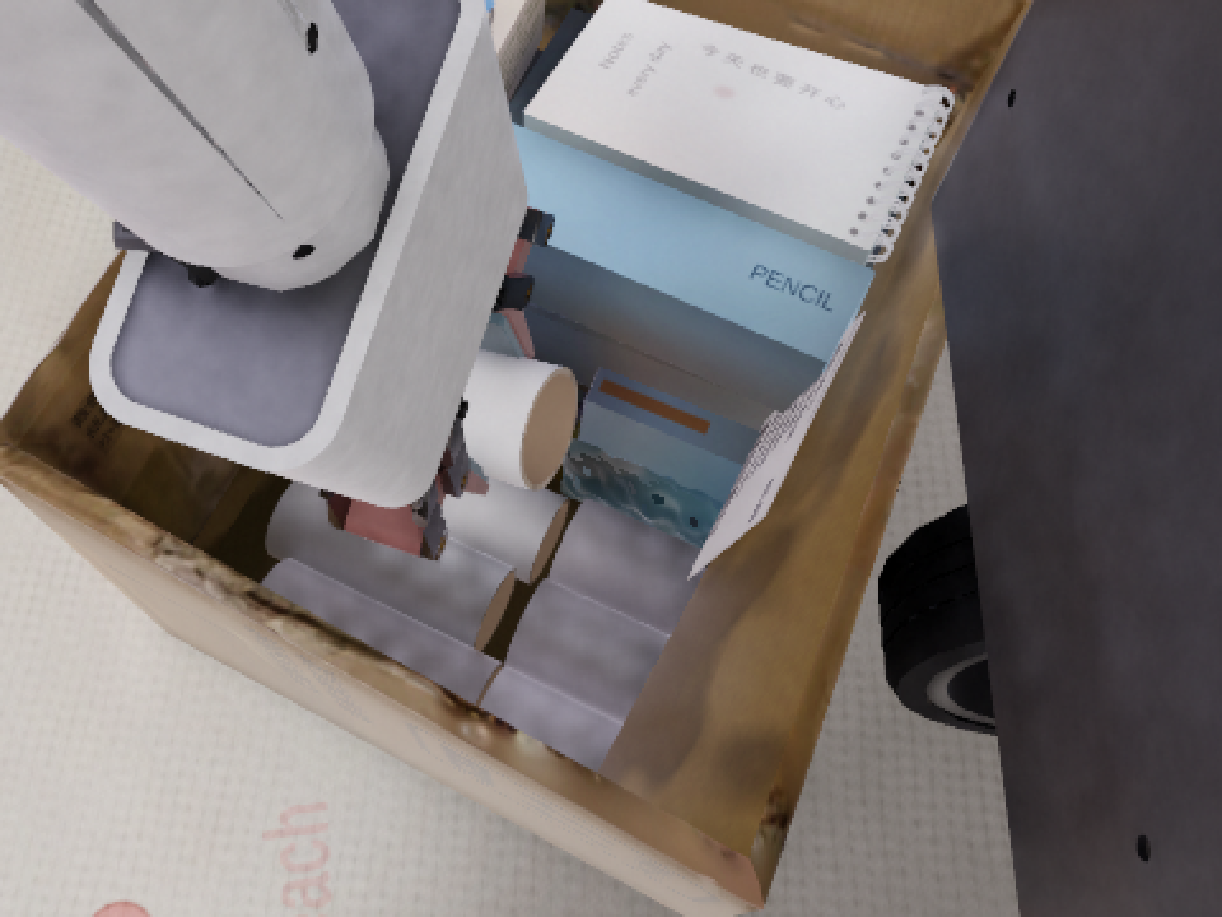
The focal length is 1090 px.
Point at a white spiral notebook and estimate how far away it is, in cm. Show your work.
Pixel: (871, 131)
Edges: (575, 43), (920, 183)
Span in pixels = √((920 - 575)² + (183 - 43)²) = 372 px
Real span ≈ 13.9 cm
Depth = focal length × real span / span in pixels = 1090 × 13.9 / 372 = 40.7 cm
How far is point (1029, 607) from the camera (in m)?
0.236
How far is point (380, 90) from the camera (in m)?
0.172
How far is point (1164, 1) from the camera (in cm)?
19.5
